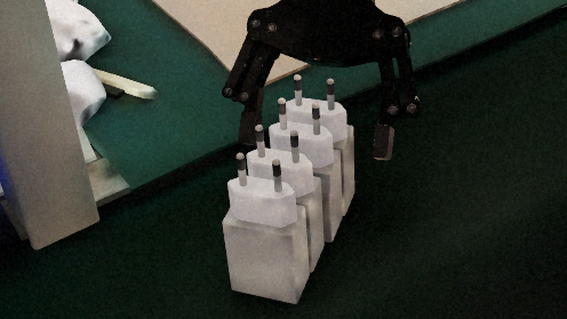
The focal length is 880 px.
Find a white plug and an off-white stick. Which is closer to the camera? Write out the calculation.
White plug: at (270, 246), depth ~ 43.4 cm
Off-white stick: at (116, 81), depth ~ 61.5 cm
Comparison: 43.4 < 61.5
Answer: white plug
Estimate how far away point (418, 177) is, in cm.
52.3
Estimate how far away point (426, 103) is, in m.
0.582
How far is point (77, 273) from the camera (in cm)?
48.9
